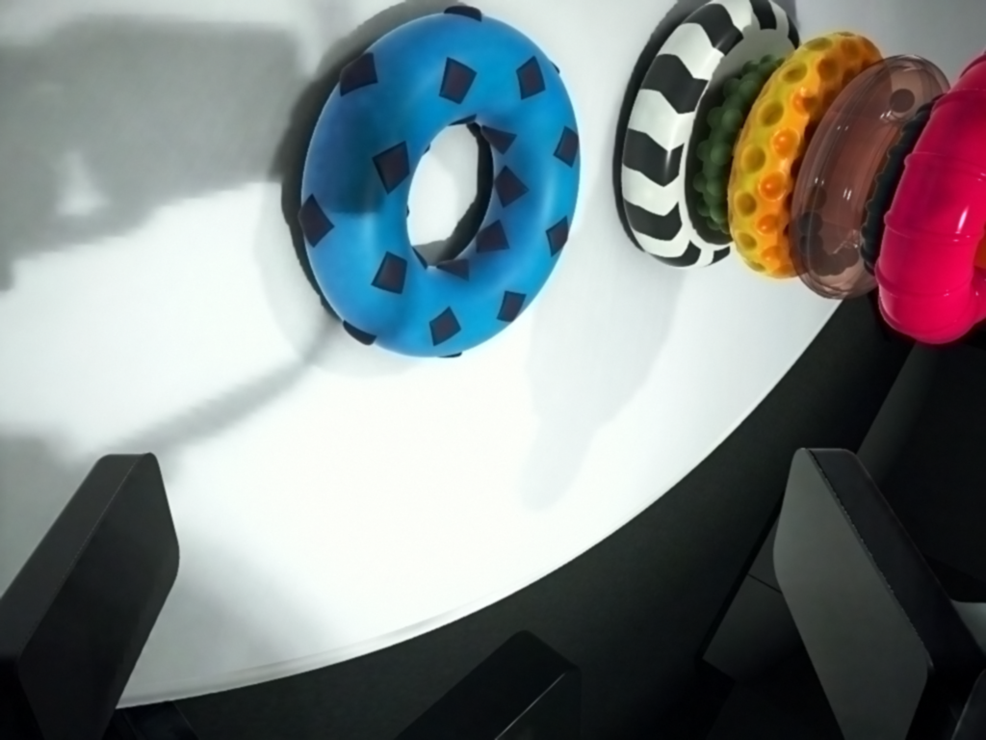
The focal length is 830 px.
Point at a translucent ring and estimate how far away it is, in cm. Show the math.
Location: (829, 203)
Opposite edges: (815, 292), (901, 54)
Span in the image = √((901 - 815)² + (292 - 54)²) = 253 px
Physical span ≈ 7.9 cm
Depth = focal length · physical span / span in the image = 830 · 7.9 / 253 = 25.9 cm
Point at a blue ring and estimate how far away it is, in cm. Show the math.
Location: (417, 75)
Opposite edges: (394, 352), (486, 16)
Span in the image = √((486 - 394)² + (352 - 16)²) = 348 px
Physical span ≈ 9.1 cm
Depth = focal length · physical span / span in the image = 830 · 9.1 / 348 = 21.7 cm
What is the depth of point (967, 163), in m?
0.229
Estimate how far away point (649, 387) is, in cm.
39.0
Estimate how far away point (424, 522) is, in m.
0.304
